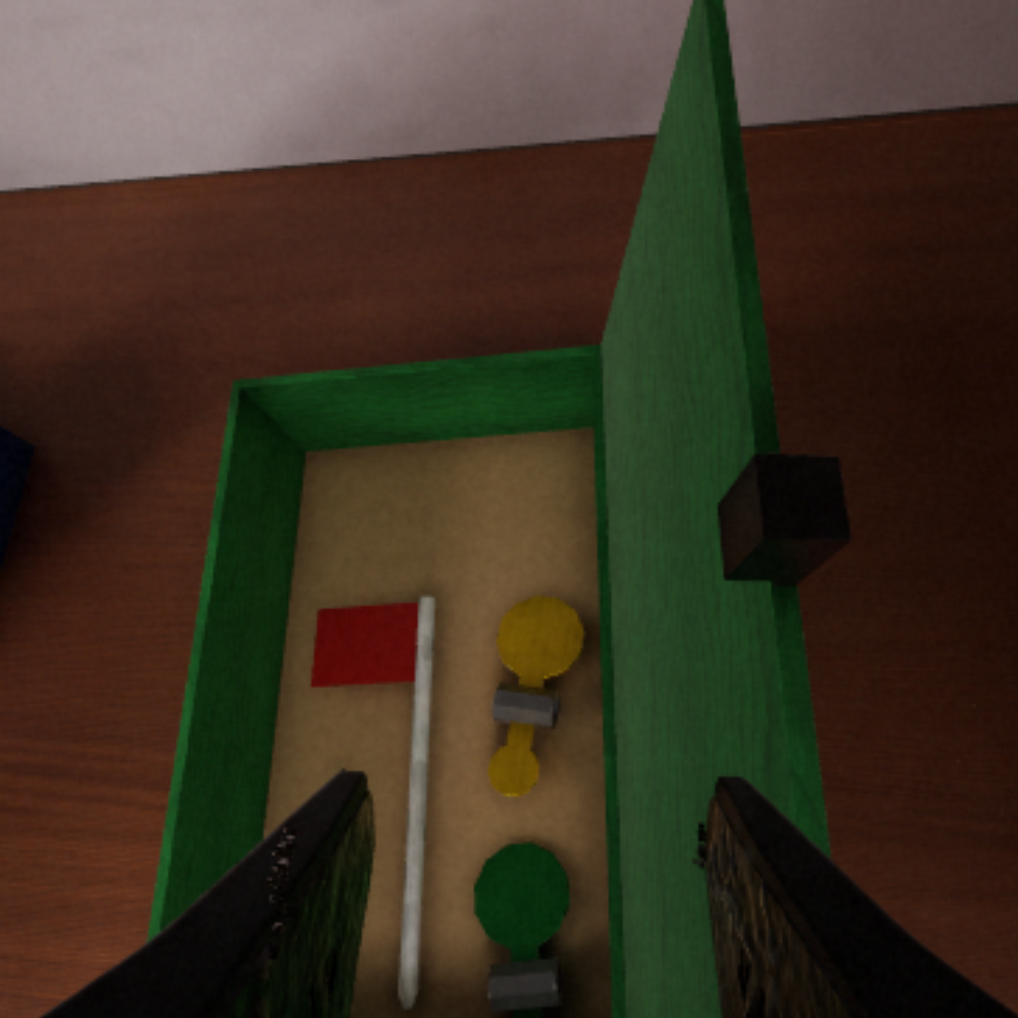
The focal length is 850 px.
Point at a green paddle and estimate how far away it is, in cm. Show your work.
Pixel: (520, 915)
Endpoints: (487, 973), (563, 973)
Size in the image = 563 - 487 = 76 px
Physical size: about 3.3 cm
Depth = focal length * physical size / size in the image = 850 * 3.3 / 76 = 36.9 cm
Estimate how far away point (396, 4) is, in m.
0.479
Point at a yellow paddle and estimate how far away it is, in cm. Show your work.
Pixel: (545, 623)
Endpoints: (530, 787), (542, 598)
Size in the image = sqrt((542 - 530)^2 + (787 - 598)^2) = 189 px
Physical size: about 9.5 cm
Depth = focal length * physical size / size in the image = 850 * 9.5 / 189 = 42.7 cm
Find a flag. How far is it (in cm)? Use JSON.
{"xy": [399, 640], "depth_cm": 44.5}
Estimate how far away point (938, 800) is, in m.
0.388
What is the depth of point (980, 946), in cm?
36.4
